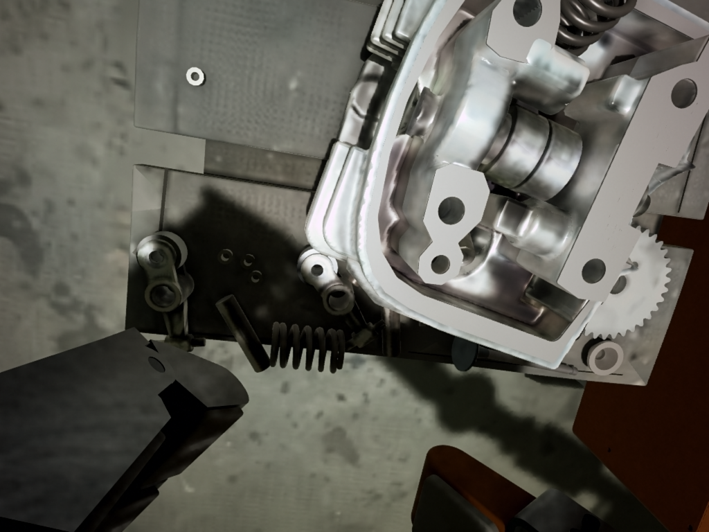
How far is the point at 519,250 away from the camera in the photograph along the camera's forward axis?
0.531 ft

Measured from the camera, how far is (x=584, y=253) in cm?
13.4

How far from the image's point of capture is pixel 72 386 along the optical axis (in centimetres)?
7.2

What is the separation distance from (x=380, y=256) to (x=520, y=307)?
0.07 meters

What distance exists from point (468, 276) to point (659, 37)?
11.0cm

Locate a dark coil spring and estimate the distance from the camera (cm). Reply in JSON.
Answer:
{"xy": [281, 329], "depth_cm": 21.7}

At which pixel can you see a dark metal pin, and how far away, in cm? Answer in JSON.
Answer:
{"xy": [228, 310], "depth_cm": 21.7}

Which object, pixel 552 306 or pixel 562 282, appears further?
pixel 552 306

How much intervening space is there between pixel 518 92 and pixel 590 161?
3.4 centimetres

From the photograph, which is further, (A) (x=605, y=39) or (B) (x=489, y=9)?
(A) (x=605, y=39)

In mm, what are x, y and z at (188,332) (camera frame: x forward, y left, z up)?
(228, 88, -35)

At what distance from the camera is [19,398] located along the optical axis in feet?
0.20

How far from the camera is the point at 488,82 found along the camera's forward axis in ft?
0.40

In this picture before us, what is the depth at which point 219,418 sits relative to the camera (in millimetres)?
113

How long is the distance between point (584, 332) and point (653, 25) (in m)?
0.16

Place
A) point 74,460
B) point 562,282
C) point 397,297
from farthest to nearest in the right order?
1. point 397,297
2. point 562,282
3. point 74,460

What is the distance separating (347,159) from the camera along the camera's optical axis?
0.505 feet

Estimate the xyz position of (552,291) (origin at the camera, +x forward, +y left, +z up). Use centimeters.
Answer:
(20.0, -9.2, -1.2)

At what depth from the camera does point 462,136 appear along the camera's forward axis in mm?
124
